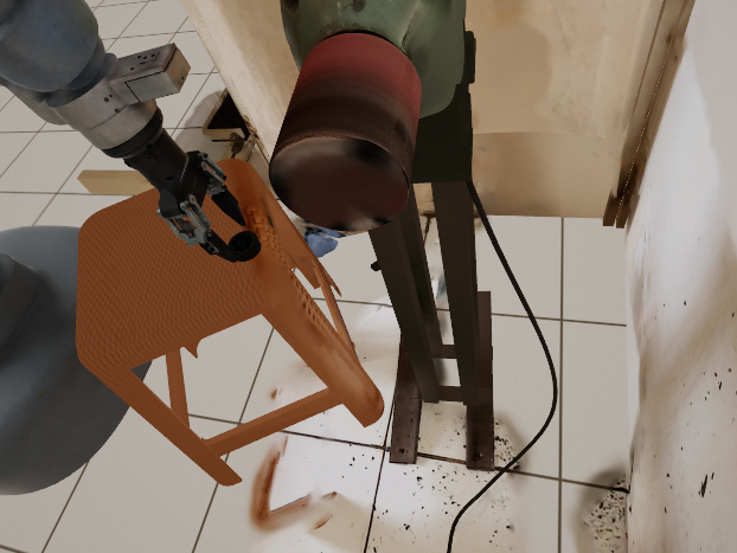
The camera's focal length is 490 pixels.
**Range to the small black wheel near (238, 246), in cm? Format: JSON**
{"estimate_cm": 63.3}

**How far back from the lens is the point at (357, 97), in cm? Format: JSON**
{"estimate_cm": 25.5}

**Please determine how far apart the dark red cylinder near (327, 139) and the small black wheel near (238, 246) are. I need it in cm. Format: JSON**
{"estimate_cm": 42.0}

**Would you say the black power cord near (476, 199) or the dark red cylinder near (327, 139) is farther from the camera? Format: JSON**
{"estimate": "black power cord"}

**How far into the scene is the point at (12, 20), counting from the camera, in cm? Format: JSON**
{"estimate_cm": 36.1}

